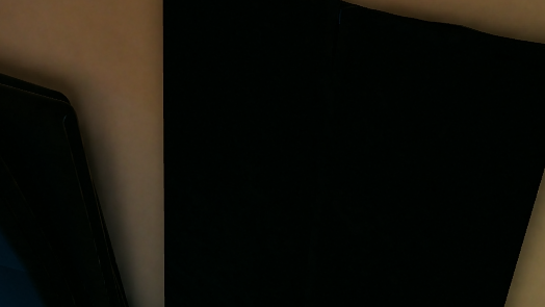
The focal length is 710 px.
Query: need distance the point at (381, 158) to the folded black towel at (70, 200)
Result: Around 0.147 m.
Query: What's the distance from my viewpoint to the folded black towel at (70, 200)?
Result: I'd say 0.324 m.
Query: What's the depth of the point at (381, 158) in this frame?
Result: Estimated at 0.259 m.
